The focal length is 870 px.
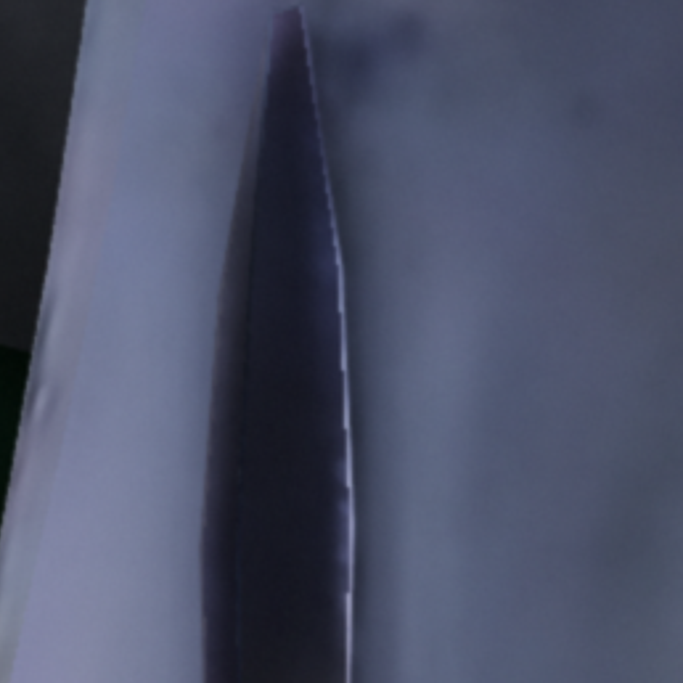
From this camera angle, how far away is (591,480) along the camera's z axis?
13.1 centimetres

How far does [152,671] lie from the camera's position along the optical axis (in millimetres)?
126

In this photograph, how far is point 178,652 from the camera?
0.126m

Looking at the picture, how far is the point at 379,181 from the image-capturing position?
5.10 inches

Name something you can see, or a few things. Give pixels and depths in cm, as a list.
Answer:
- dark scissors (260, 652): 11.9 cm

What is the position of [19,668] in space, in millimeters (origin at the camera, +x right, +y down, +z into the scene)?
(-50, 51, 125)

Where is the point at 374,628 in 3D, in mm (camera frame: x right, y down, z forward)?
(5, 44, 128)

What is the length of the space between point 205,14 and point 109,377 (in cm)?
5.1

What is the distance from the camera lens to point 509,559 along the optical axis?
13.0 cm

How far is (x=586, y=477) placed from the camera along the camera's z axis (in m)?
0.131

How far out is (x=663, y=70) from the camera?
13.2 centimetres

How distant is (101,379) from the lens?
4.98 inches
